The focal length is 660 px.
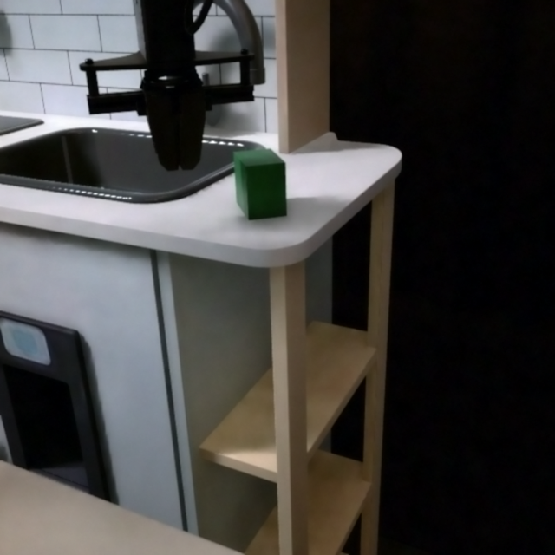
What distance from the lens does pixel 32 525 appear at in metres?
0.351

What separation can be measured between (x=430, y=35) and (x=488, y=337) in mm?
615

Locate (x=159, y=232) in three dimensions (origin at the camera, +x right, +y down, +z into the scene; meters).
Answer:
(-0.074, -0.028, 0.416)

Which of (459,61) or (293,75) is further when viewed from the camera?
(459,61)

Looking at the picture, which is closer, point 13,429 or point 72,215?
point 72,215

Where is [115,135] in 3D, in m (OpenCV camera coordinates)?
(-0.163, -0.143, 0.668)

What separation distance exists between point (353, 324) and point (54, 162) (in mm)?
876

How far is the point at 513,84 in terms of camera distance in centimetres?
126.4

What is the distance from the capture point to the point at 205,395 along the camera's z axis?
20.10 inches

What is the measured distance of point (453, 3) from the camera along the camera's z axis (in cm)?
122.7

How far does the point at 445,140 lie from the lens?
4.355ft

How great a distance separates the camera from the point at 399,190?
1446mm

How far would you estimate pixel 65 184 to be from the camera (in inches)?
19.70

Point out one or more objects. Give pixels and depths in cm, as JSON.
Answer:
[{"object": "green block", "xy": [266, 171], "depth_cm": 41.9}]

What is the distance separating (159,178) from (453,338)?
0.875 m

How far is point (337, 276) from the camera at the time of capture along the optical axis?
1.617 metres

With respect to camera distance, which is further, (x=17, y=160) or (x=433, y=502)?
(x=433, y=502)

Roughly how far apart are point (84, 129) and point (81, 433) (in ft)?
1.033
